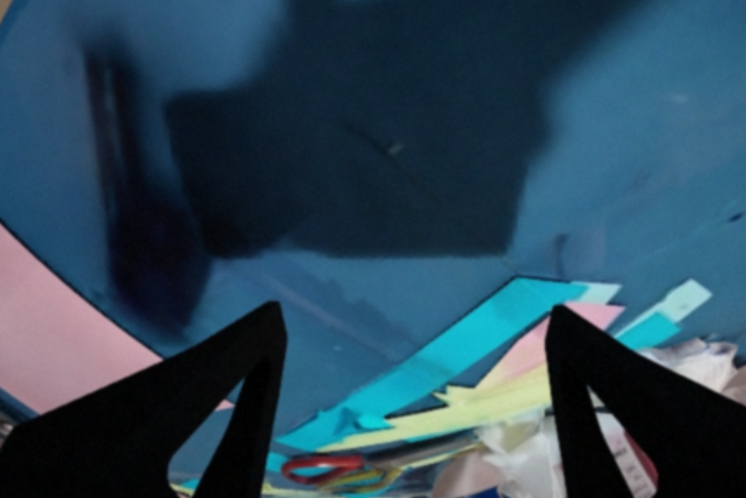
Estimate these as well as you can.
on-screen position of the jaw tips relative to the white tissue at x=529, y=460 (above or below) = above
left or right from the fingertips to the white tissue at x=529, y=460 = right
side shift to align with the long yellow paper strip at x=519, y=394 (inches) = right by 2.4
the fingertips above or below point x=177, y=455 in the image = above
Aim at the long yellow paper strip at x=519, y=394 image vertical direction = down
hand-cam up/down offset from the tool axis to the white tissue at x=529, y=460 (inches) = down by 7.7
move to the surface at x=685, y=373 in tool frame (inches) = right by 6.4, down by 4.6, forward by 2.8
